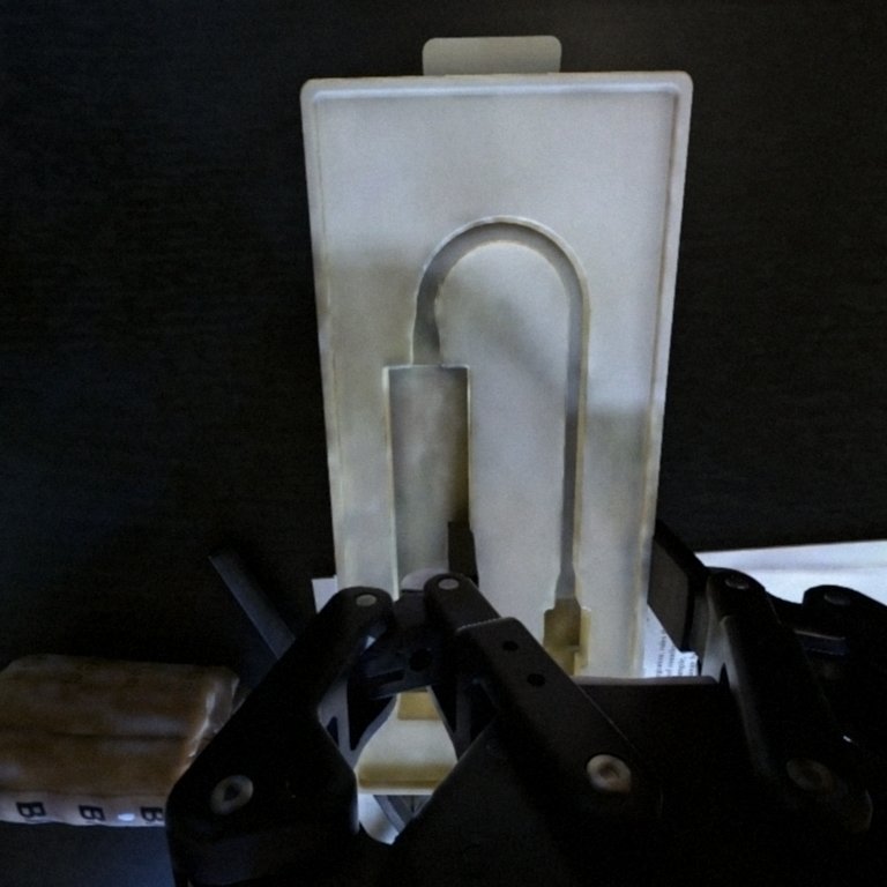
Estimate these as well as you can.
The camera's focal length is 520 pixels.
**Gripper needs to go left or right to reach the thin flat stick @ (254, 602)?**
left

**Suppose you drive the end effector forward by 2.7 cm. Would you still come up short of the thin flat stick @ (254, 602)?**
no

